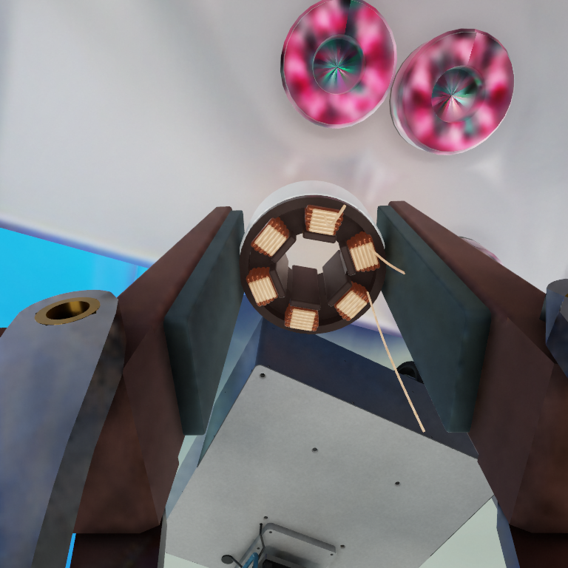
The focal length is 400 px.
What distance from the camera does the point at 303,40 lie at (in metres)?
0.117

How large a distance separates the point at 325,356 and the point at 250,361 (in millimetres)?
161

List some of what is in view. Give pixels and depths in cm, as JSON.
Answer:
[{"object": "wound stator", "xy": [301, 302], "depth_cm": 9.7}, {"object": "pink stator", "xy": [357, 69], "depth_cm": 12.5}]

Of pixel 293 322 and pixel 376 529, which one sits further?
pixel 376 529

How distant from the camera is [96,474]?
1.69 inches

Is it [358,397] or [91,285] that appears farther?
[358,397]

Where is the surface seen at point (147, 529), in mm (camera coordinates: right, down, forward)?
(-16, 29, 47)

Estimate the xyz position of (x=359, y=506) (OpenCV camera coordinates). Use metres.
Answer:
(0.157, 0.460, 0.831)

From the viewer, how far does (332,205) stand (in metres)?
0.089

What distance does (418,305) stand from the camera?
6.9 cm

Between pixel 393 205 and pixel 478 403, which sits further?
pixel 393 205

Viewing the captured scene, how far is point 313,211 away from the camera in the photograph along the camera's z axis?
87 millimetres

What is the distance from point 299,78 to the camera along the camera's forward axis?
121 mm

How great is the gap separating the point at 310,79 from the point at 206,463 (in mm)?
810

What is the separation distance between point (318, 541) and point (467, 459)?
371 mm

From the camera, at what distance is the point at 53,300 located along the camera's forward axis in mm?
43

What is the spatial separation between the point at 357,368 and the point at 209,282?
2.703 feet

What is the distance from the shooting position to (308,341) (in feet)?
2.789
